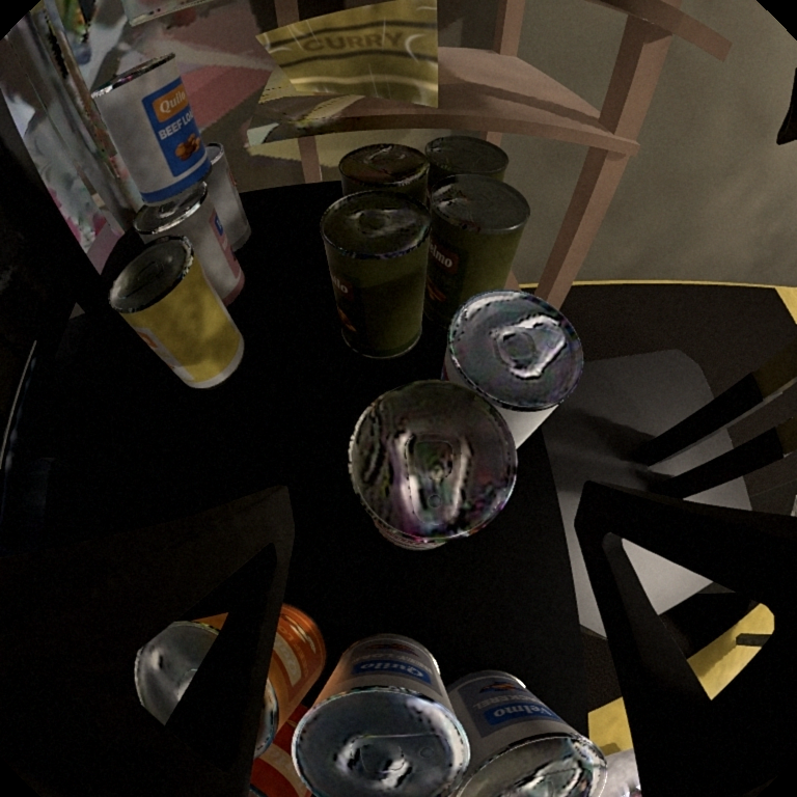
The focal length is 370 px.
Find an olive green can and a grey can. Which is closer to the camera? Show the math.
Olive green can: pixel (393, 232), depth ~ 15.9 cm
Grey can: pixel (419, 440), depth ~ 11.5 cm
Comparison: 11.5 < 15.9
Closer: grey can
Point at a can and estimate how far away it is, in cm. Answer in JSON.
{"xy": [204, 336], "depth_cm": 18.3}
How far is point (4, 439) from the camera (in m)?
0.12
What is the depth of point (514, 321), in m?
0.14
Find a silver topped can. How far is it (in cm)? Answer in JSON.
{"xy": [504, 357], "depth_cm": 12.9}
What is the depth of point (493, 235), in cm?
16.1
